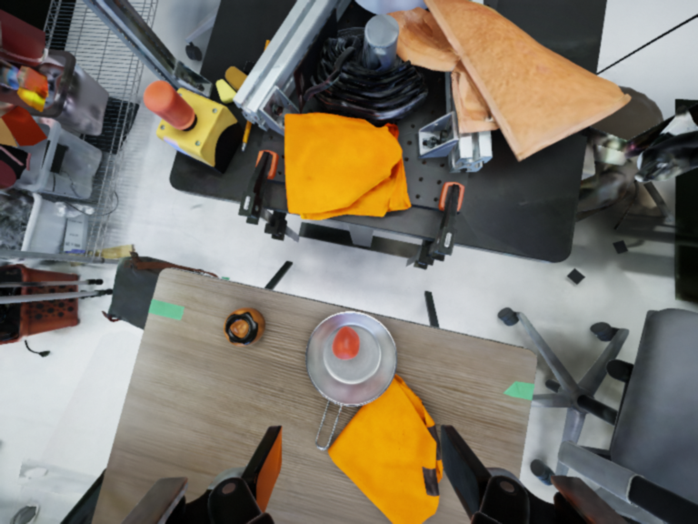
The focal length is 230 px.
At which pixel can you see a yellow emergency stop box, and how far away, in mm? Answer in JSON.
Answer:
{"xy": [213, 145], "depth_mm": 314}

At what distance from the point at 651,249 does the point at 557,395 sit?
779mm

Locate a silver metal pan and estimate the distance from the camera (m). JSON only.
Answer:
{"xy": [349, 375], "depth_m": 0.360}

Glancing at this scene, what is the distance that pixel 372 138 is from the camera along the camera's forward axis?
0.995 ft

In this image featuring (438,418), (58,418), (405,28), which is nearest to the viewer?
(405,28)

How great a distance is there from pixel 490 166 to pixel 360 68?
8.68 inches

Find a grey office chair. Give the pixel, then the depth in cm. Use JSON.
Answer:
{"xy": [648, 418], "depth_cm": 48.7}

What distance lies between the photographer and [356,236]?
0.83 m

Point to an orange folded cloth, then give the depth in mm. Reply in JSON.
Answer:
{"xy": [391, 423], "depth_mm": 342}

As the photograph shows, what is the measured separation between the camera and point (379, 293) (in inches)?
41.45

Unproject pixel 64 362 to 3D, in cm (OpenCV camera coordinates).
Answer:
(-140.6, 49.5, 112.8)

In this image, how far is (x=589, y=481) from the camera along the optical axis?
0.93m

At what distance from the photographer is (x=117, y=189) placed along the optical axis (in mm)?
1187

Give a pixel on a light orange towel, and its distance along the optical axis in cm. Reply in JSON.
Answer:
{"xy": [505, 57], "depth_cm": 26.2}

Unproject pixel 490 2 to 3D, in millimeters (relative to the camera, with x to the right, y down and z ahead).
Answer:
(210, -386, 340)

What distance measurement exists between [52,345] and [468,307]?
202.2cm

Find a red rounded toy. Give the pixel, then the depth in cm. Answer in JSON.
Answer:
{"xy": [344, 350], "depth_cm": 32.4}

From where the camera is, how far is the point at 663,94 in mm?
1039

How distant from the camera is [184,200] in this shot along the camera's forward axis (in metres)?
1.16

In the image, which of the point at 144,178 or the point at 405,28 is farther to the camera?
the point at 144,178

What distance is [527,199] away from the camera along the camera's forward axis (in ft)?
1.06

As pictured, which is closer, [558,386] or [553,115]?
[553,115]

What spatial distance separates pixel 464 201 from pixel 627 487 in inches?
24.98
